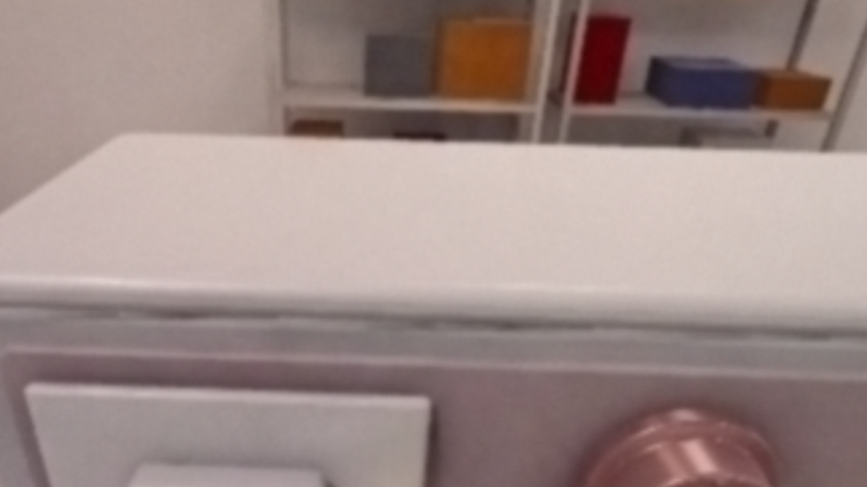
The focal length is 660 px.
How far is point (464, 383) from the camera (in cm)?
16.1
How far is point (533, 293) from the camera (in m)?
0.150
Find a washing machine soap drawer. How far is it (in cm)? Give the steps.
Location: (97, 442)
Edges: (42, 455), (425, 471)
Apparent size = sqrt((425 - 42)^2 + (471 - 455)^2) = 383 px
Physical size: about 9.9 cm
Distance from the camera = focal length * physical size / apparent size = 660 * 9.9 / 383 = 17.1 cm
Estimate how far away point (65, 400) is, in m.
0.162
